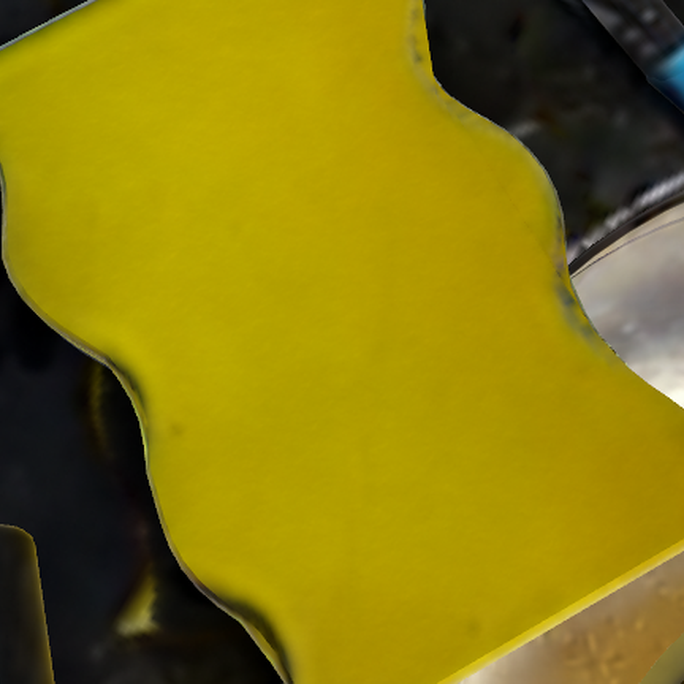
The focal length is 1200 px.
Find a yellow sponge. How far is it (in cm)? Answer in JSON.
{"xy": [395, 339], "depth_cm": 16.4}
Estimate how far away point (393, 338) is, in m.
0.164
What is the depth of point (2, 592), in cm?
10.2
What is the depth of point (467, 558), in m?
0.159
